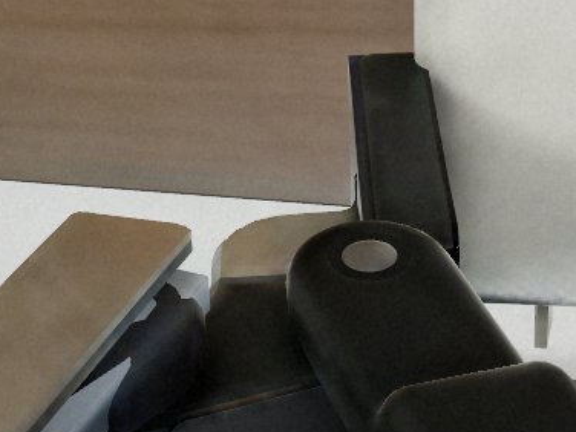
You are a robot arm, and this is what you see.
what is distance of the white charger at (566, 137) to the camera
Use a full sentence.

The white charger at (566, 137) appears at a camera distance of 157 mm.

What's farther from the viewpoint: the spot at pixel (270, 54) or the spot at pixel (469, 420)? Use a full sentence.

Of the pair the spot at pixel (270, 54) and the spot at pixel (469, 420), the one farther out is the spot at pixel (270, 54).

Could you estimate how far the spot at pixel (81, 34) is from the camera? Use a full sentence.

The spot at pixel (81, 34) sits 445 mm from the camera.

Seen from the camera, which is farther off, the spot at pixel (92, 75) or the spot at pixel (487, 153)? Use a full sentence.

Comparing the spot at pixel (92, 75) with the spot at pixel (487, 153), the object at greater depth is the spot at pixel (92, 75).

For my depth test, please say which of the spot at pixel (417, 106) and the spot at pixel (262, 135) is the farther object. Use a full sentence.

Measured from the camera, the farther of the spot at pixel (417, 106) and the spot at pixel (262, 135) is the spot at pixel (262, 135).

